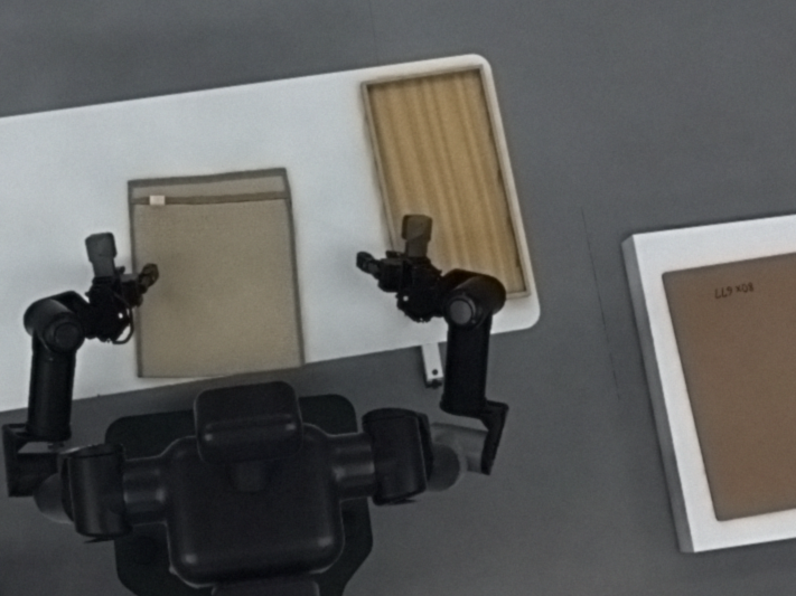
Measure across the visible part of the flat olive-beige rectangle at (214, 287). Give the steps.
True span ≈ 41.7 cm
Edges: (205, 174), (222, 375)
Span in pixels = sqrt((222 - 205)^2 + (375 - 174)^2) = 202 px
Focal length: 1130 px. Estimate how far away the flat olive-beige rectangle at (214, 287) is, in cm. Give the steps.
Depth = focal length * true span / span in pixels = 1130 * 41.7 / 202 = 233.3 cm
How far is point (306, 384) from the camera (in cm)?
305.6
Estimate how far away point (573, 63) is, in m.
3.260
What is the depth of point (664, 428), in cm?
303.3
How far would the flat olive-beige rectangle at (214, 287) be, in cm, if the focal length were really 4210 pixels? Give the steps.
Depth = focal length * true span / span in pixels = 4210 * 41.7 / 202 = 869.1 cm
